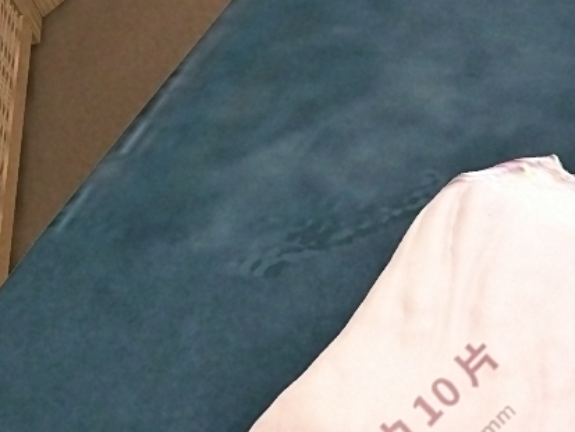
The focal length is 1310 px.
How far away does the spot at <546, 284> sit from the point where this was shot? about 41.3 centimeters
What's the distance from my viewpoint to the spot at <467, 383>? about 40.7 centimeters
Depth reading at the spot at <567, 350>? about 40.5 centimeters
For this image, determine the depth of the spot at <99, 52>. about 144.5 centimeters
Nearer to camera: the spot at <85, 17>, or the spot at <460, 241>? the spot at <460, 241>
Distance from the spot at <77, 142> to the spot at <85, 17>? about 16.1 centimeters
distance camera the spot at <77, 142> about 139.9 centimeters
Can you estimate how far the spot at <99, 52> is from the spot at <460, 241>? about 107.4 centimeters
